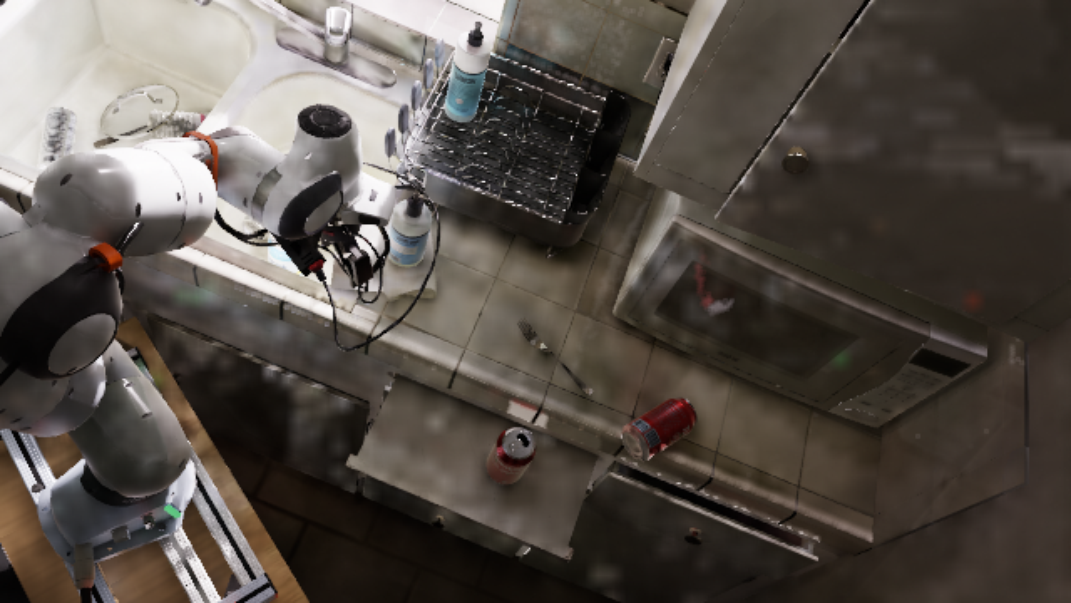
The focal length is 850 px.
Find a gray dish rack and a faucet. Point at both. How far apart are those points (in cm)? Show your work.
Gray dish rack: at (551, 201), depth ≈ 161.2 cm
Faucet: at (293, 39), depth ≈ 166.7 cm
Gap in the image plane ≈ 60.0 cm
Depth gap = 166.7 - 161.2 = 5.5 cm
Straight-line distance = √(gap in the image plane² + depth gap²) = √(60.0² + 5.5²) = 60.3 cm
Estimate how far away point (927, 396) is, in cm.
140.2
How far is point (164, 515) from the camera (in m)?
1.308
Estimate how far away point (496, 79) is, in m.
1.668
